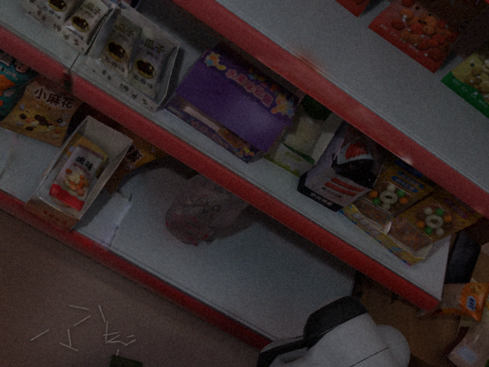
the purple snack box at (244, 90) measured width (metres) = 0.21
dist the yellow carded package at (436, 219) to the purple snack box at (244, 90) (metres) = 0.49
